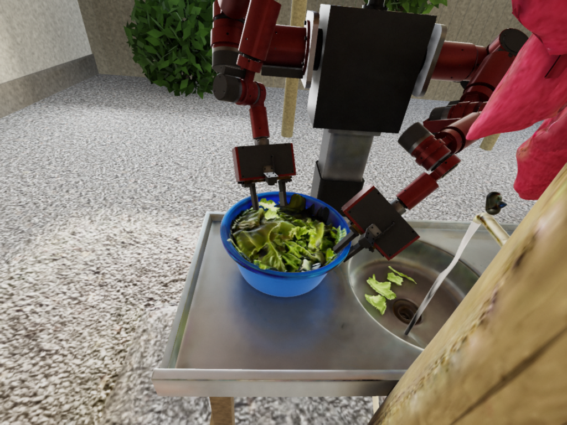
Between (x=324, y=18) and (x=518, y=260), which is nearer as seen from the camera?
(x=518, y=260)

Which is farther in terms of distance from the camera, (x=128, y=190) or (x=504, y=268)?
(x=128, y=190)

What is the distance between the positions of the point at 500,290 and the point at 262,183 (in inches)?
90.73

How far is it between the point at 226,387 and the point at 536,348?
0.448 m

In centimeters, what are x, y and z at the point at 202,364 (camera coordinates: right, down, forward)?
(-15.3, 28.7, 54.5)

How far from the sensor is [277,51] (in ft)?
2.664

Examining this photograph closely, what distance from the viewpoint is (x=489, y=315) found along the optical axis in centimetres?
25.3

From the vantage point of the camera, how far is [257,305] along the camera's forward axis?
0.659 m

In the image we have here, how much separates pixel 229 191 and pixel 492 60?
6.167ft

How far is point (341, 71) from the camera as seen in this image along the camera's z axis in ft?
2.678

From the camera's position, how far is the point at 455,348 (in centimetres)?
29.3

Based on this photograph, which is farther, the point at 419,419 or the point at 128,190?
the point at 128,190

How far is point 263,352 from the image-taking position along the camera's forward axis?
0.573 m

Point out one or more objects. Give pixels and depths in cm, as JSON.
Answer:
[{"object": "lettuce leaf", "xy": [269, 215], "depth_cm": 72.7}, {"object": "blue bowl", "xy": [287, 287], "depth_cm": 62.6}]

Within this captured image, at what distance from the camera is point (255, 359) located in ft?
1.835

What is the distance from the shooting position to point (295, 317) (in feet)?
2.102

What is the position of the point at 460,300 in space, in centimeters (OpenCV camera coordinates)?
(51.4, 25.6, 83.6)

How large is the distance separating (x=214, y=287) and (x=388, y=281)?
528 mm
